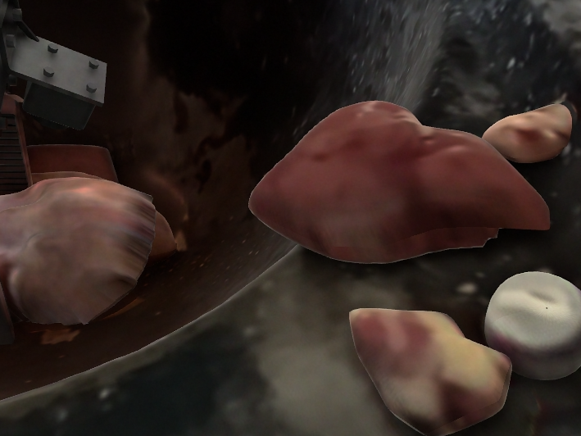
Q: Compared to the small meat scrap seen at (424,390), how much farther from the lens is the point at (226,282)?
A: about 9.0 in
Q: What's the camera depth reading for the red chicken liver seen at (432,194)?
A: about 8.0 in
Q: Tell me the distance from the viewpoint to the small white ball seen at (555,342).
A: about 6.9 in
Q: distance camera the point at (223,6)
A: about 19.6 in
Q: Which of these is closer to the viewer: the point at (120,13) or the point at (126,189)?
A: the point at (126,189)
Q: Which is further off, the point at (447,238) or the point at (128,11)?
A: the point at (128,11)
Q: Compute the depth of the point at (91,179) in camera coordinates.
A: about 13.8 in
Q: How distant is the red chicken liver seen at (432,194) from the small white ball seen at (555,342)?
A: about 2.1 in
